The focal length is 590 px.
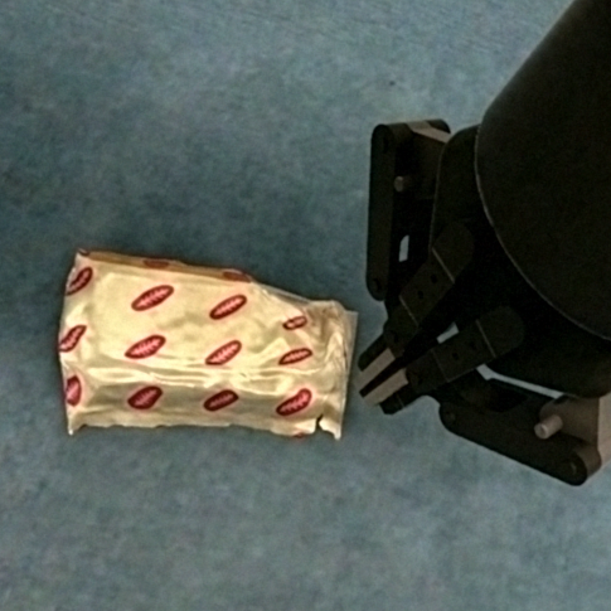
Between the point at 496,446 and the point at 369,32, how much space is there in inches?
13.88

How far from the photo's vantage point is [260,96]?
16.41 inches

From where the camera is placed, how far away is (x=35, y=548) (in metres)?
0.324

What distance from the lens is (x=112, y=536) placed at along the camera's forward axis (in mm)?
326

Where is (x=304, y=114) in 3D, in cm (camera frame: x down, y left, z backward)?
(-12.4, -0.5, -41.3)

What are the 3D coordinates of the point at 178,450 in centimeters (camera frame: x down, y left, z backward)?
(8.2, 6.6, -34.0)

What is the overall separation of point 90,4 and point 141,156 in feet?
0.365

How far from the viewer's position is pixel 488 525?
324mm

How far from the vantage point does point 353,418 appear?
346mm

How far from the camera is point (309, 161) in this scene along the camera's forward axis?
40.2 centimetres

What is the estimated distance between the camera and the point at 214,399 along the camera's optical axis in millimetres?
336

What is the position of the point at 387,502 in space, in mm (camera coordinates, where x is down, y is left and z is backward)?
(115, -49, -329)

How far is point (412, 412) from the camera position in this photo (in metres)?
0.347

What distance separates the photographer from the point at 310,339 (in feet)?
1.120
